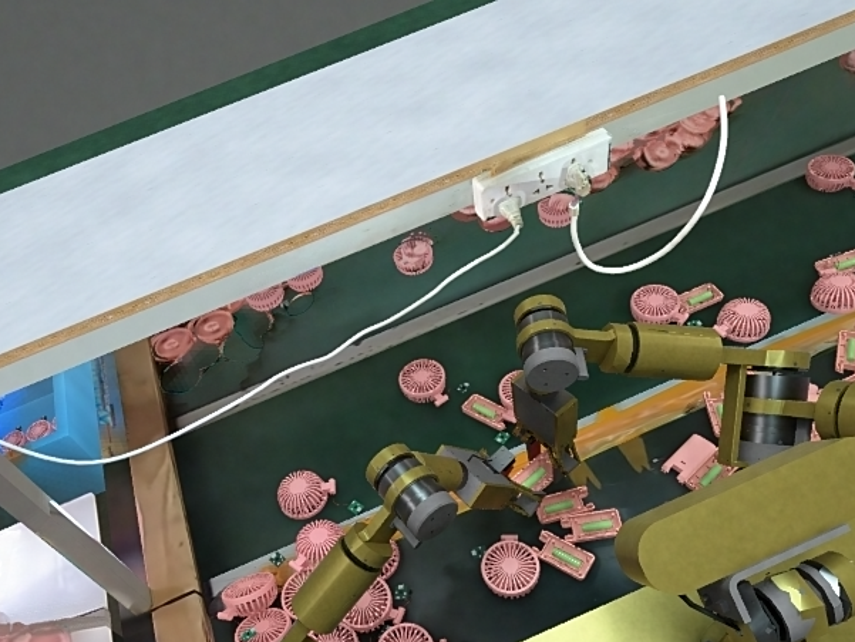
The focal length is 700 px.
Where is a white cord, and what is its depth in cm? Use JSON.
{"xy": [575, 237], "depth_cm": 90.2}
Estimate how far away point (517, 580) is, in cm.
110.9
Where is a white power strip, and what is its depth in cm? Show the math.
Pixel: (554, 158)
Endpoints: (473, 198), (611, 143)
Size in pixels = sqrt((611 - 473)^2 + (198 - 143)^2) = 149 px
True size: about 17.7 cm
Distance = focal length * true size / size in pixels = 700 * 17.7 / 149 = 83.2 cm
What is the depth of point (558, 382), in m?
0.82
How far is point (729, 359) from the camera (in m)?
0.84
